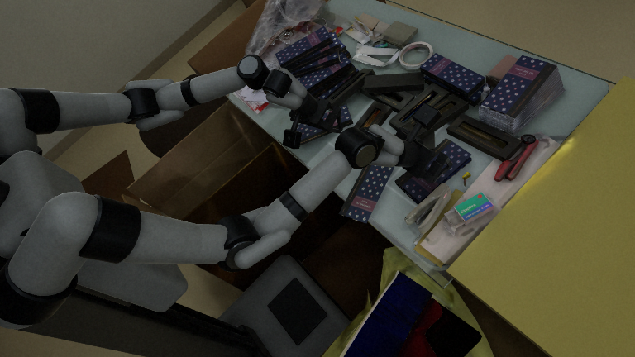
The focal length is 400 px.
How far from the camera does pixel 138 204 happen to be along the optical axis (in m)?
1.470

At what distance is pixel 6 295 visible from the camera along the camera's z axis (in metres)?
0.541

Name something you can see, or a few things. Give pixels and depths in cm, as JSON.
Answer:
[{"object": "perfume oil box", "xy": [333, 71], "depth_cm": 114.9}, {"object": "flat sleeve", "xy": [522, 86], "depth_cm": 88.6}, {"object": "dark gray tray box", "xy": [365, 117], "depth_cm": 108.8}]

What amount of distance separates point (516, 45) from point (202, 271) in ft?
6.247

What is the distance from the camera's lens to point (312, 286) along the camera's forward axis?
1.491m

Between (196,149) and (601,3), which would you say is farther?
(601,3)

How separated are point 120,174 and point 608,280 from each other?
2.598 metres

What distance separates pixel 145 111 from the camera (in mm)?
900

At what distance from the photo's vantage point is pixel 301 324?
141.4cm

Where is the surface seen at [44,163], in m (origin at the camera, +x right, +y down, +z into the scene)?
(-0.477, -0.027, 0.694)

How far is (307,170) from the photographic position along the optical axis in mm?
1440

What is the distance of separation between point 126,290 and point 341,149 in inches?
20.02

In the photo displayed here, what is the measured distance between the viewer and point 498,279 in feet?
2.480

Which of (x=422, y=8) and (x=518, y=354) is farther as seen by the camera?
(x=422, y=8)

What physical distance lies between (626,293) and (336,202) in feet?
3.568

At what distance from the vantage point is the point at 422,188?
91.4cm

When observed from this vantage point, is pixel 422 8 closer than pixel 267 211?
No

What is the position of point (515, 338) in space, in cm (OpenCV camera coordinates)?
(46.8, 37.8, 94.0)
